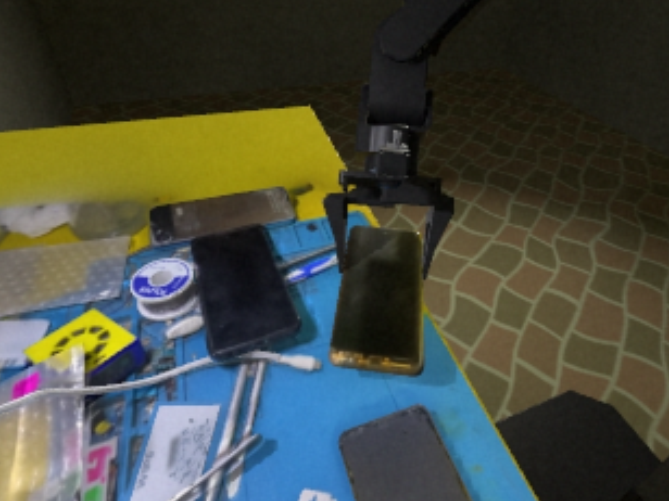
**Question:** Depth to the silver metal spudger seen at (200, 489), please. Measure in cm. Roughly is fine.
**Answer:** Somewhere near 32 cm.

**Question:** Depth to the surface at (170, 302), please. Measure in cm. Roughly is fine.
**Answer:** Somewhere near 43 cm.

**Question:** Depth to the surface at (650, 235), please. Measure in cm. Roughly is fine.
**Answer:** Somewhere near 164 cm.

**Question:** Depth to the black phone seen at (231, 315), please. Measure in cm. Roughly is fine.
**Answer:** Somewhere near 41 cm.

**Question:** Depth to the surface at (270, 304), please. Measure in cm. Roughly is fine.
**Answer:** Somewhere near 42 cm.

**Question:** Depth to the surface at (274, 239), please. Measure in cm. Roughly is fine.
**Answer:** Somewhere near 52 cm.

